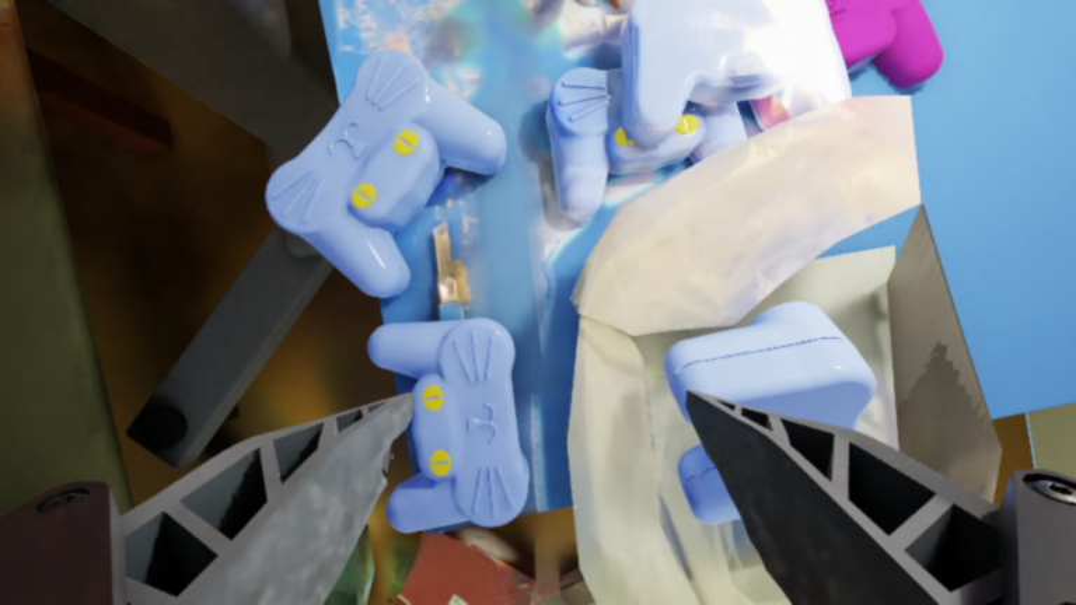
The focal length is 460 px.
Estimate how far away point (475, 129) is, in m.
0.256
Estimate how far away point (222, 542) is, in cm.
5.6
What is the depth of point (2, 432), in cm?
48.0
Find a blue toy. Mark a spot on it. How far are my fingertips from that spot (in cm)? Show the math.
Where the fingertips would meet: at (550, 400), depth ≈ 11.6 cm
Blue toy: at (481, 413), depth ≈ 26.4 cm
Forward = object depth − fingertip depth = 26.4 − 11.6 = 14.8 cm
Right of the fingertips ≈ -3.5 cm
Down from the fingertips ≈ 3.9 cm
Straight-line distance = √(forward² + right² + down²) = √(14.8² + (-3.5)² + 3.9²) = 15.7 cm
